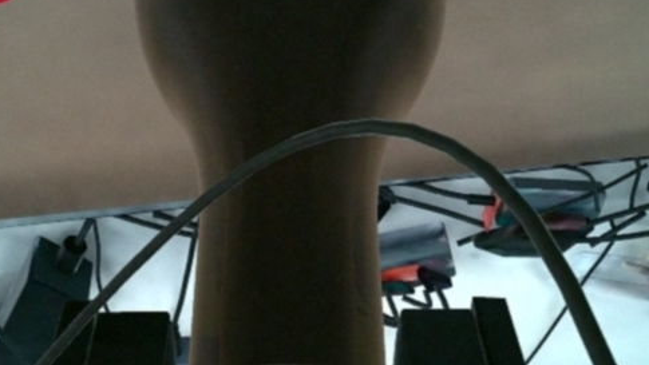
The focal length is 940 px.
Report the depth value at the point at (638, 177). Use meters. 0.807 meters
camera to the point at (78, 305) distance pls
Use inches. 5.2 inches
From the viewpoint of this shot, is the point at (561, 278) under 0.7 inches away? No
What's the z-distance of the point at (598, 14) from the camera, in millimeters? 706 millimeters
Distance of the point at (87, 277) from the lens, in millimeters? 847 millimeters
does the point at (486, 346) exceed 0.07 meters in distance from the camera Yes
